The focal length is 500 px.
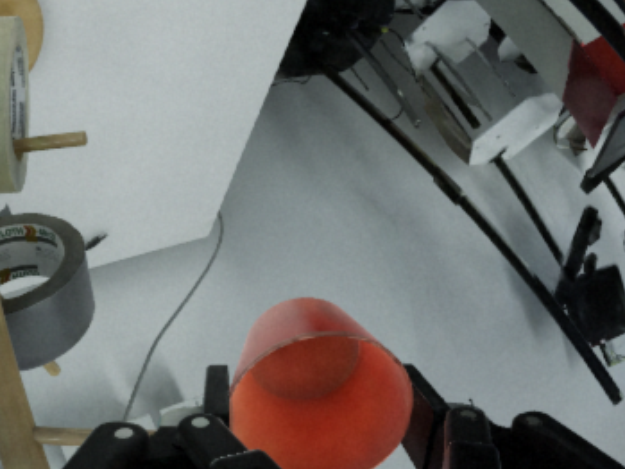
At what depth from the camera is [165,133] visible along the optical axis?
550 mm

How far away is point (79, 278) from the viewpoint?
0.884 feet

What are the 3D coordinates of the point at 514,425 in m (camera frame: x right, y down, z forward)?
(0.057, 0.049, 0.121)

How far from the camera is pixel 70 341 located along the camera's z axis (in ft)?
0.896

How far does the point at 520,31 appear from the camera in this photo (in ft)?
3.178

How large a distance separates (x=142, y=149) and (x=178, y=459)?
50.3 centimetres

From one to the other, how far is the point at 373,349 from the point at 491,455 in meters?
0.072

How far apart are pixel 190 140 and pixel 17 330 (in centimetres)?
38.8

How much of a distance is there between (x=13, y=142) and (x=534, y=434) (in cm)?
28.9

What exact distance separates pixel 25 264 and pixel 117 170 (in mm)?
271

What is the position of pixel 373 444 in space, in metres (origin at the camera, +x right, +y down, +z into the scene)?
(0.022, 0.069, 0.155)

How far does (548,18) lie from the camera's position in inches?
31.97

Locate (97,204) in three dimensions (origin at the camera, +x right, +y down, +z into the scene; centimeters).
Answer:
(-27.4, -4.4, 60.1)

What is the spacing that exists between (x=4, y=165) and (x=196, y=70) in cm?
28.5

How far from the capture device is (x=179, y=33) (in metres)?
0.429

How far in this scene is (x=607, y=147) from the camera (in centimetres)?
81.5

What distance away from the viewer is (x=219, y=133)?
0.603 metres

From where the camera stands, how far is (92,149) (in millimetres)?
505
